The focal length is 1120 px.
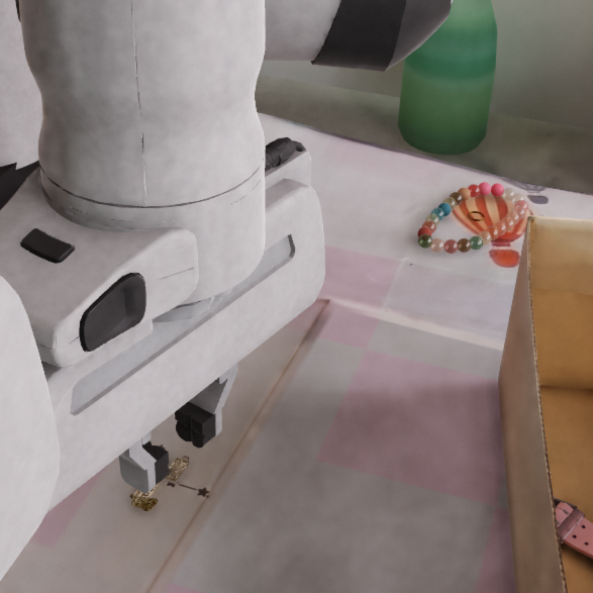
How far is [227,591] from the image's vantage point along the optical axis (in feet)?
1.806

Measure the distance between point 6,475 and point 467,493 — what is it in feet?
1.355

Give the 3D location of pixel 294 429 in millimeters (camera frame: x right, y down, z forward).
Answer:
(-1, 76, 644)

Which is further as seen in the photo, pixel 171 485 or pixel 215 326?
pixel 171 485

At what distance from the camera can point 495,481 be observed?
615 millimetres

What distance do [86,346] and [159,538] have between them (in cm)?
20.1

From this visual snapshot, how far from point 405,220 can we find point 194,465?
11.54 inches

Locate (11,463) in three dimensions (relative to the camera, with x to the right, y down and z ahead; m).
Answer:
(-0.058, 0.034, 0.231)

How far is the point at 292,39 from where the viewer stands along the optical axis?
472mm

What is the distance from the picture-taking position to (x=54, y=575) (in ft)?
1.822

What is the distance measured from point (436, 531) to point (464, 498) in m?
0.030

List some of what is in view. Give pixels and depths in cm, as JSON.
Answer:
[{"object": "multicoloured bead bracelet", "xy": [491, 231], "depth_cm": 80.5}]

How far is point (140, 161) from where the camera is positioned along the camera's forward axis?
0.404m

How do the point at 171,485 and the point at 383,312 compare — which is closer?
the point at 171,485

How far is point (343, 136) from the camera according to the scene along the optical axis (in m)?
0.928

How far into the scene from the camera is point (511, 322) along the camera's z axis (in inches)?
25.16

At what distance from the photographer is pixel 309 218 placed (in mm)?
531

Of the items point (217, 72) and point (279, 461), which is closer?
point (217, 72)
